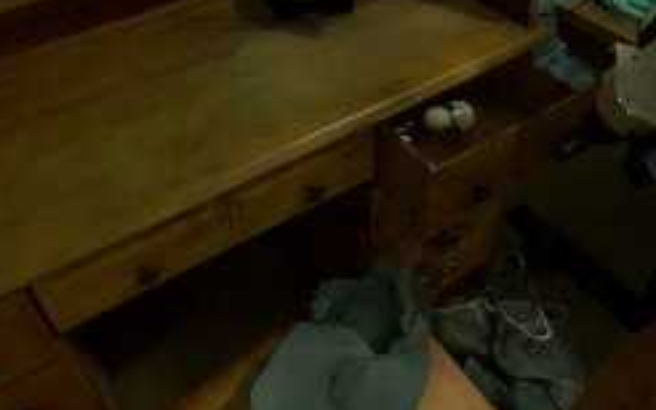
Say whether the blue cloth located at <364, 384> is located less than 80in from the camera that shot this.
a. Yes b. No
Answer: a. Yes
How far is the blue cloth located at <364, 384> from the surface at <564, 408>?
a. 37.2in b. 21.1in c. 6.8in d. 11.9in
Answer: b. 21.1in
Give me the range from the camera to the surface at <593, 304>.
a. 34.3in b. 62.0in
Answer: b. 62.0in
Work out which of the surface at <564, 408> and the surface at <348, 91> is closer to the camera.
a. the surface at <348, 91> b. the surface at <564, 408>
Answer: a. the surface at <348, 91>
